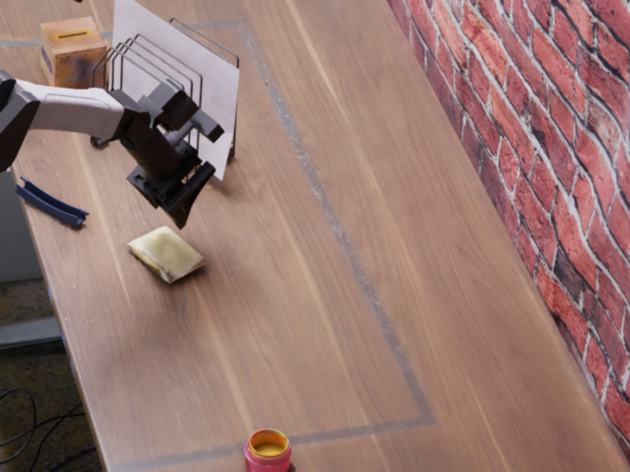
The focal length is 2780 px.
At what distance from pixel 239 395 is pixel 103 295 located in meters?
0.30

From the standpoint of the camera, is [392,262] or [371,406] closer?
[371,406]

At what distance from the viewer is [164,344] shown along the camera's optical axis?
4159mm

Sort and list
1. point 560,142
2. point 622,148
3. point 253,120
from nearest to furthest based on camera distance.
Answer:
1. point 622,148
2. point 560,142
3. point 253,120

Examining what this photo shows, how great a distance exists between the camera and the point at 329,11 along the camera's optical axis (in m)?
4.87

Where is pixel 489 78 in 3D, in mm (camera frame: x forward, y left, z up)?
(4433, -278, 251)

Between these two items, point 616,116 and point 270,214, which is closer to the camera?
point 616,116

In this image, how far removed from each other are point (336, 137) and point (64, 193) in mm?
473

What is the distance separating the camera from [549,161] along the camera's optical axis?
13.923 ft

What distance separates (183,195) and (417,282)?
15.68 inches

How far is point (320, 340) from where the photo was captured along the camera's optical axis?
4.19m

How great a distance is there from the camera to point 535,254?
4.30 metres

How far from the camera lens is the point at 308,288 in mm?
4282

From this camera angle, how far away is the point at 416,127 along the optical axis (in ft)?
15.16

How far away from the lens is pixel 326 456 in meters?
4.00

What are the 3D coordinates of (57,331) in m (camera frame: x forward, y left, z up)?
(5.426, 0.502, -0.187)

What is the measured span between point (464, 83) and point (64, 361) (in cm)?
123.2
